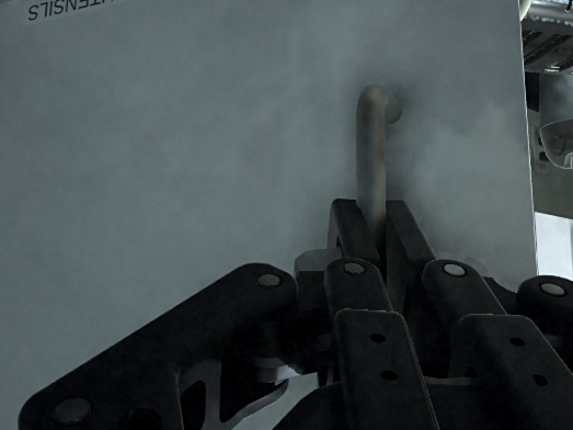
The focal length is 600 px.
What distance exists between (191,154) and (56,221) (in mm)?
66

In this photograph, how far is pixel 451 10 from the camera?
0.624 feet

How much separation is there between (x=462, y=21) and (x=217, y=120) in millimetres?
89

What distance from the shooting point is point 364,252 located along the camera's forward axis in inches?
5.45

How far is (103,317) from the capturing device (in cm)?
22.3

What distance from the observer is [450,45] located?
18.9 cm

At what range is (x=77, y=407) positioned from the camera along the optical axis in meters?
0.084

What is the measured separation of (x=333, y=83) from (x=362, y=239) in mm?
76

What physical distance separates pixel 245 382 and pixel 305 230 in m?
0.079

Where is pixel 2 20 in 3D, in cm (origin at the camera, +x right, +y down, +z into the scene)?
(-13.2, -9.0, 27.1)

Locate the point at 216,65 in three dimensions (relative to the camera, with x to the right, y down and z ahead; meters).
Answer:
(-0.026, -0.056, 0.221)

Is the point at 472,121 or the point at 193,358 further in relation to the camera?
the point at 472,121

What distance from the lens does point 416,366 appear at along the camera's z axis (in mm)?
93

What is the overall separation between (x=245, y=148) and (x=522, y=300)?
0.114 m

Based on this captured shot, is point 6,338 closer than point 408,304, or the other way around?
point 408,304

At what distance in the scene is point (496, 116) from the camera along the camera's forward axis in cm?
18.0

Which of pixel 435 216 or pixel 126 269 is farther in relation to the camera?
pixel 126 269

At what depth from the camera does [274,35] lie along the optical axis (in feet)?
0.701

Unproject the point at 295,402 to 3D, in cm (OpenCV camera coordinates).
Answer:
(0.3, 5.8, 19.1)

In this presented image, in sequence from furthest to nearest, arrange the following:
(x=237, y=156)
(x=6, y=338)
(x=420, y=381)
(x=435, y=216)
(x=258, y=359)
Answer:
(x=6, y=338) → (x=237, y=156) → (x=435, y=216) → (x=258, y=359) → (x=420, y=381)

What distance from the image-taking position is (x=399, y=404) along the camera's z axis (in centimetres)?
8.5

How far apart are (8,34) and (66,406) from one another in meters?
0.235

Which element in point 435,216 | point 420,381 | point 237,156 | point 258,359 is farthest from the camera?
point 237,156
